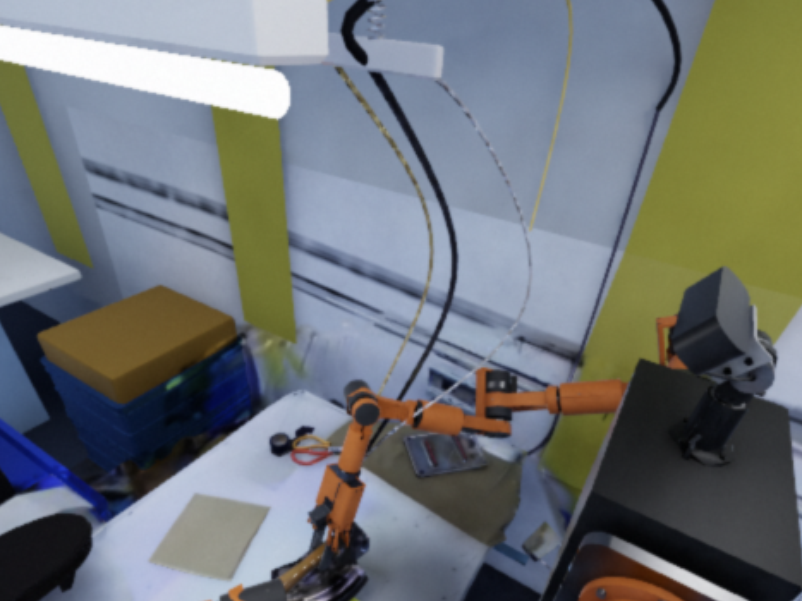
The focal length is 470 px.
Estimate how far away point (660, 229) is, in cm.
106.0
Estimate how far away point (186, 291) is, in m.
2.17
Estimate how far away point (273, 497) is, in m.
1.21
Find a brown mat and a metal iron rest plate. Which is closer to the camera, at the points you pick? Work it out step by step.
Brown mat: at (462, 502), depth ~ 123.4 cm
Metal iron rest plate: at (428, 449), depth ~ 136.4 cm
Depths: 123.4 < 136.4
Answer: brown mat
